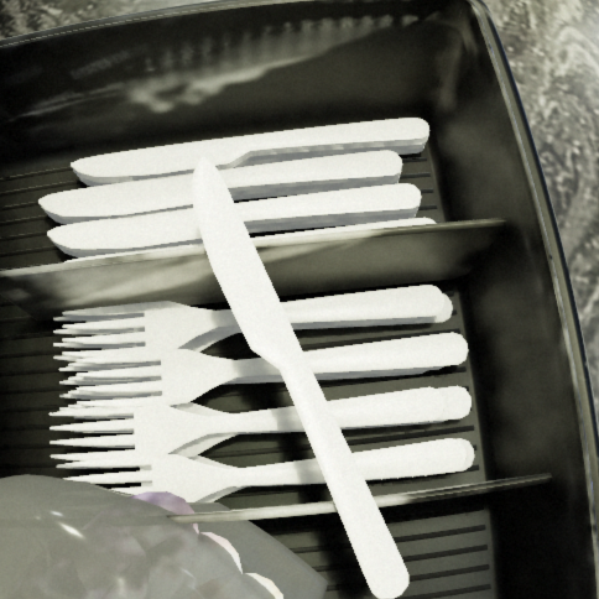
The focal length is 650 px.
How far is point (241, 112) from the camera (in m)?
0.28
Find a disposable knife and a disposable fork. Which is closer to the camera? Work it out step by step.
Disposable knife: pixel (141, 162), depth ≈ 27.2 cm
Disposable fork: pixel (165, 477), depth ≈ 23.6 cm
Depths: 23.6 < 27.2
Answer: disposable fork
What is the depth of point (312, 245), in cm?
21.6
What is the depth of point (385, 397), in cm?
23.6
